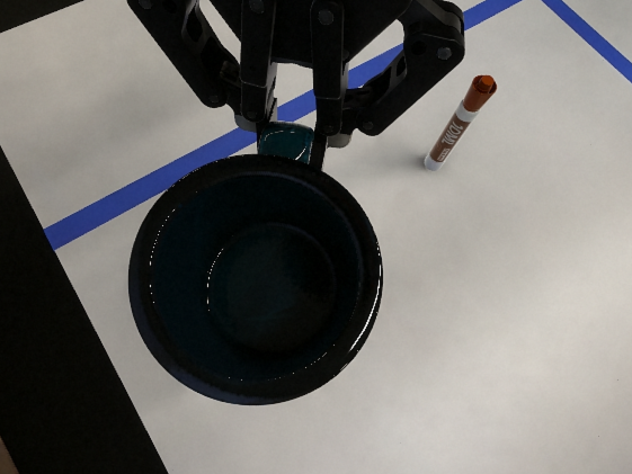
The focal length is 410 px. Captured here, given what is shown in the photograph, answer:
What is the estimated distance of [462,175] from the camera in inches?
16.02

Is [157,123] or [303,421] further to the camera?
[157,123]

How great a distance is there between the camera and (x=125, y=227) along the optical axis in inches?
14.37

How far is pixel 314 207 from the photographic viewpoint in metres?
0.19

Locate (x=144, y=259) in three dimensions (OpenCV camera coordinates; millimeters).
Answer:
(-70, 9, 165)

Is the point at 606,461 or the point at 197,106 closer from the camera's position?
the point at 606,461

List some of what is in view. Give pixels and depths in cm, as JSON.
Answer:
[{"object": "dark teal mug", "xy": [240, 298], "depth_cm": 24.0}, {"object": "marker", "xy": [441, 155], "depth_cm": 37.9}]

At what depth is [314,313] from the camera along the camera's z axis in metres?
0.24

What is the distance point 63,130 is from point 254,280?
291mm

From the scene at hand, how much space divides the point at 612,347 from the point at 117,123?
50.5 cm

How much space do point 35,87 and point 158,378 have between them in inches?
12.65

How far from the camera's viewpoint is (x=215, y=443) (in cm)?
31.3

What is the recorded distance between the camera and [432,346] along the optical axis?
0.35 meters

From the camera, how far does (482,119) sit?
431 mm

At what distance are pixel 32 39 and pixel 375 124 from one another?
1.436 ft

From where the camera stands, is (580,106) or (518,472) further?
(580,106)

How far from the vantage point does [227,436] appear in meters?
0.32

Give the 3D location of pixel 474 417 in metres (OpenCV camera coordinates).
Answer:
(0.129, 0.146, 0.331)
